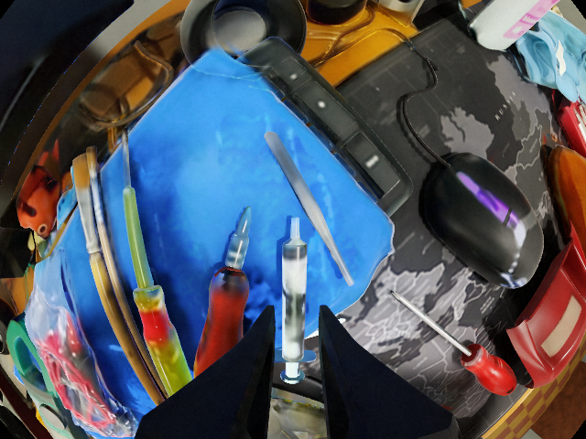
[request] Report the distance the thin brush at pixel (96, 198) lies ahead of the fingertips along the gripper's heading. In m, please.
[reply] 0.018m
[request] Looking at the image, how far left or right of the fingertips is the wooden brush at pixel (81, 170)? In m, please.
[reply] 0.123m left
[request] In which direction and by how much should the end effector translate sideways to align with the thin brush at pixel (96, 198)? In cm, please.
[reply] 10.7cm left
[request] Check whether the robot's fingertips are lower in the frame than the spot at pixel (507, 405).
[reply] no
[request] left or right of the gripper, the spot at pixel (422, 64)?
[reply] right
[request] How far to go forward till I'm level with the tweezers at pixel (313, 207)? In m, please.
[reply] 0.026m
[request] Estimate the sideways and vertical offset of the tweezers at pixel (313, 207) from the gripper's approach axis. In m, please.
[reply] 0.007m right, 0.042m up
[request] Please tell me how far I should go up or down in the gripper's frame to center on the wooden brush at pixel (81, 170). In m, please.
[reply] 0.067m up
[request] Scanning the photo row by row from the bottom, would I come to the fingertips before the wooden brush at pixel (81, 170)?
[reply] yes
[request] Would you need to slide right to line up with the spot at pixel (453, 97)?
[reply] yes
